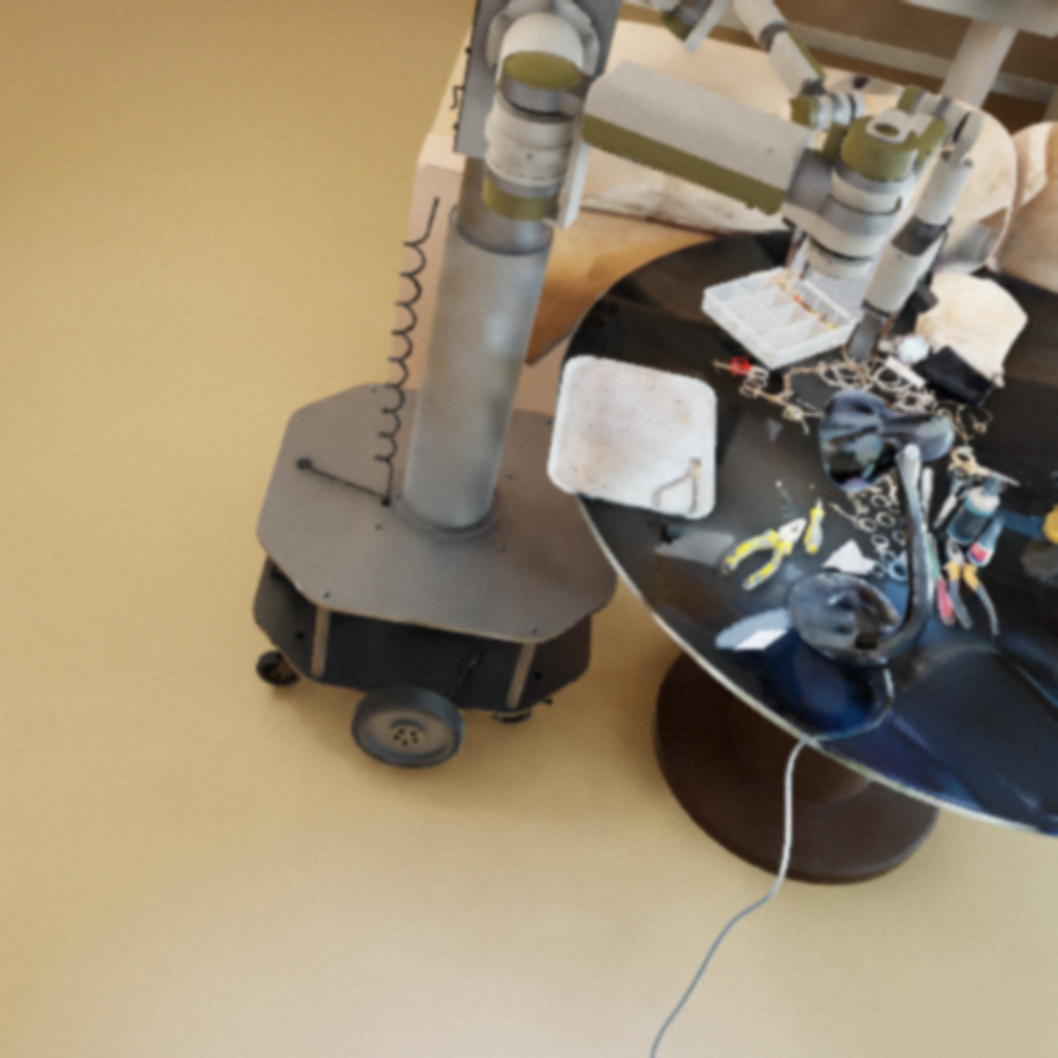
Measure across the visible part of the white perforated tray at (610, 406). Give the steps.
Actual size ~ 23.6 cm
Opposite edges: (556, 420), (714, 452)
Size in the image = sqrt((714 - 556)**2 + (452 - 420)**2) = 161 px
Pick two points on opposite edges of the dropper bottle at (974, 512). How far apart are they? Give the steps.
Actual size ~ 8.6 cm
Opposite edges: (955, 541), (987, 493)
Size in the image = sqrt((987 - 955)**2 + (541 - 493)**2) = 58 px
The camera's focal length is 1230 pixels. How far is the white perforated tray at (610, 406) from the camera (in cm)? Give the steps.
Depth = focal length * actual size / size in the image = 1230 * 23.6 / 161 = 180.3 cm
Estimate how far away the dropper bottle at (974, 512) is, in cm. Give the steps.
Depth = focal length * actual size / size in the image = 1230 * 8.6 / 58 = 182.4 cm
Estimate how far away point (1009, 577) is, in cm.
172.8
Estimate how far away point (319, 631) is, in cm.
204.8
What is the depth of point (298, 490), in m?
2.145
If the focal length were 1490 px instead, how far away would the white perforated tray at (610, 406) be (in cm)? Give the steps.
Depth = focal length * actual size / size in the image = 1490 * 23.6 / 161 = 218.4 cm
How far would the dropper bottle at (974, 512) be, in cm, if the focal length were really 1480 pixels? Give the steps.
Depth = focal length * actual size / size in the image = 1480 * 8.6 / 58 = 219.4 cm
